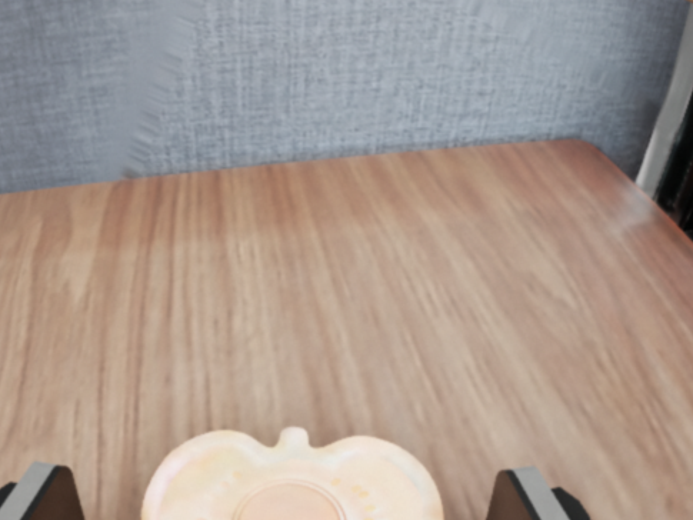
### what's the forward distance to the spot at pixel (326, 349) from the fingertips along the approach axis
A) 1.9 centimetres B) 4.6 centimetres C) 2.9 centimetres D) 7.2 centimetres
D

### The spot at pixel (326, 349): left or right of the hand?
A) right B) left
A

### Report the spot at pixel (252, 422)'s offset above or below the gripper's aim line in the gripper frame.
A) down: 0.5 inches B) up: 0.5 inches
A

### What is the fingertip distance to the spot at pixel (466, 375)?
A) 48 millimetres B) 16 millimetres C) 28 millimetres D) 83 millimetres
D

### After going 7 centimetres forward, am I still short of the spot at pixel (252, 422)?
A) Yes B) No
B

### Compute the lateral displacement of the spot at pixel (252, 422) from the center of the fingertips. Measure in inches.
left: 0.4 inches

